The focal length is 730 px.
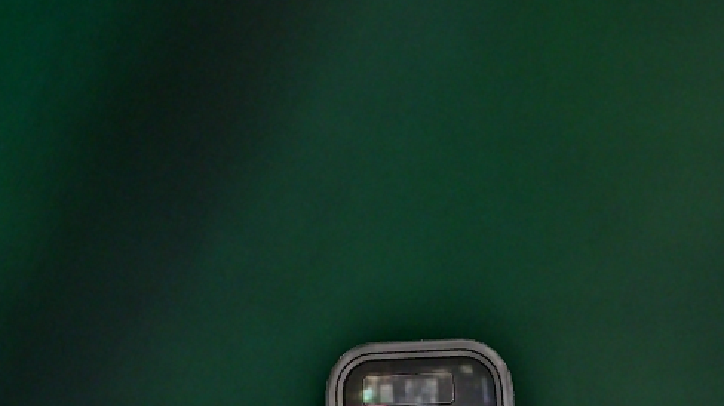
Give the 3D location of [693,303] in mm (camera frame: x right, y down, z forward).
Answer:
(67, 20, 146)

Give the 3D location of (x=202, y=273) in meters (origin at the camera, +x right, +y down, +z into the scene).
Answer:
(-0.035, 0.015, 0.161)

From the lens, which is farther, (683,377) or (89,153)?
(89,153)

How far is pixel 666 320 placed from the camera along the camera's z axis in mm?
146

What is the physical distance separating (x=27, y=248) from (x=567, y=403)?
123 millimetres

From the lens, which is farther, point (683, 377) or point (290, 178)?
point (290, 178)

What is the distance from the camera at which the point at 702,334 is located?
14.4cm

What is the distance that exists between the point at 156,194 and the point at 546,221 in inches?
3.43

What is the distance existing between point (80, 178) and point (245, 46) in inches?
1.95

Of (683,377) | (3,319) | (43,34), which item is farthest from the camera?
(43,34)

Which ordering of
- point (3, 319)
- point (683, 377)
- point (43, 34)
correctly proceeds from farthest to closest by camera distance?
point (43, 34)
point (3, 319)
point (683, 377)

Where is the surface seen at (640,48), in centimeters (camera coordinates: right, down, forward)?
(6.2, -3.5, 16.4)

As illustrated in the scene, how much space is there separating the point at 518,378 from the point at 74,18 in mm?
137

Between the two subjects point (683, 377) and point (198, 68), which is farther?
point (198, 68)

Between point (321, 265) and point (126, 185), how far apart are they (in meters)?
0.050

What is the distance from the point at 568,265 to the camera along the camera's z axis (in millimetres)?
152

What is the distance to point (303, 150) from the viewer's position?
0.167 metres

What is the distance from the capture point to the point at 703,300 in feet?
0.480

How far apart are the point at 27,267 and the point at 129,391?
39 millimetres

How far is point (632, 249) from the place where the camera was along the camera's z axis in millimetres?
151

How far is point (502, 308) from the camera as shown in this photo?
0.494ft

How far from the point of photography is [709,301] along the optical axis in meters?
0.146

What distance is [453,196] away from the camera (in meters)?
0.159
